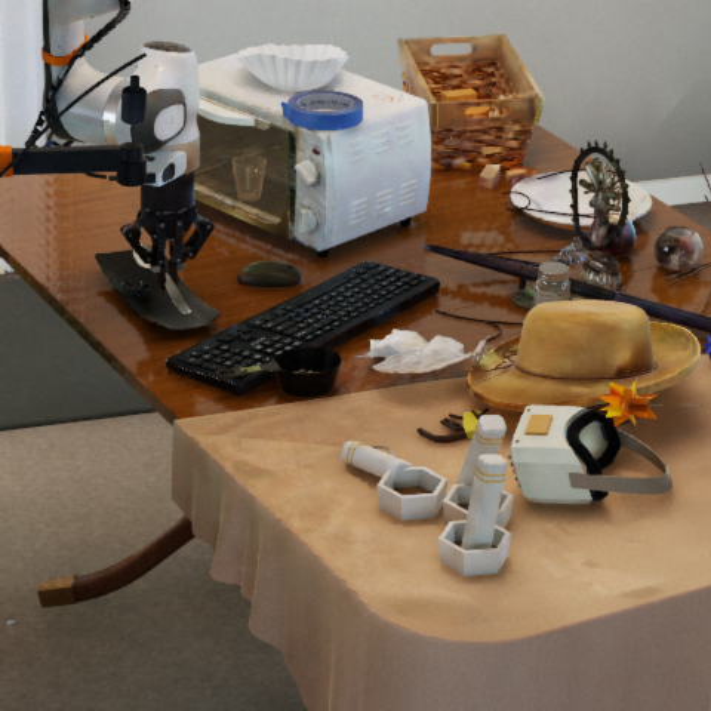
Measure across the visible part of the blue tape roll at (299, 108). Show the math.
True span ≈ 11.8 cm
Opposite edges: (283, 110), (362, 110)
Apparent span = 362 - 283 = 79 px
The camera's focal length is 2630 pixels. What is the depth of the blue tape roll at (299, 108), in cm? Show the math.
Distance = focal length × true span / apparent span = 2630 × 11.8 / 79 = 392.8 cm
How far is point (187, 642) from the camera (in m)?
4.371
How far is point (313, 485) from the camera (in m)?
3.271
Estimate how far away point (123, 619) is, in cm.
442.6
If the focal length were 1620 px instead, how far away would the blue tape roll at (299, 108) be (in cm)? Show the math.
Distance = focal length × true span / apparent span = 1620 × 11.8 / 79 = 242.0 cm
